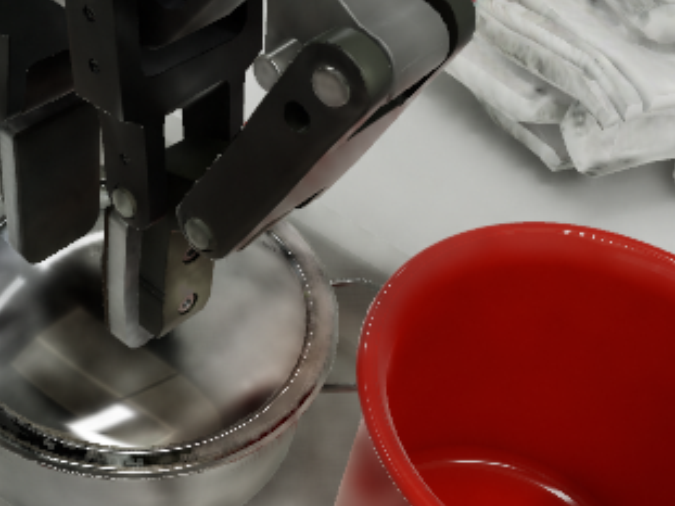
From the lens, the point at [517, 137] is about 15.2 inches away.
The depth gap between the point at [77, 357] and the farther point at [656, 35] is 4.3 inches.
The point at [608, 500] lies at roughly 10.9 inches from the camera.
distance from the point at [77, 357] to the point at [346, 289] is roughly 3.6 inches
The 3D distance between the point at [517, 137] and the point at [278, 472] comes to 6.4 inches.
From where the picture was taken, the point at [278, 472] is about 10.9 inches away.
